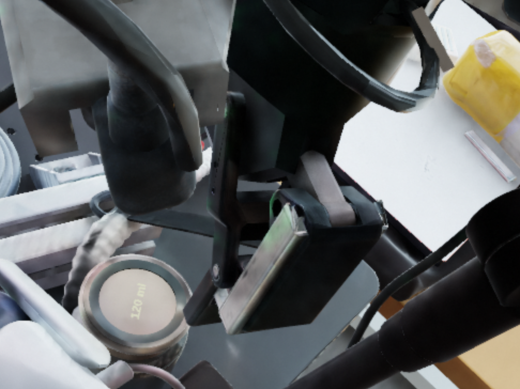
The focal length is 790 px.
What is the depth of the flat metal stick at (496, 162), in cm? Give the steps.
Physical size ≈ 5.9 cm
Edge pixels: (467, 131), (513, 181)
Apparent size = sqrt((513 - 467)^2 + (181 - 131)^2) = 68 px
Depth = focal length * physical size / apparent size = 790 * 5.9 / 68 = 68.5 cm
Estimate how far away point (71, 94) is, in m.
0.133
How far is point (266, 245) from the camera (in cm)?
23.2
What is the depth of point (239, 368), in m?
0.457
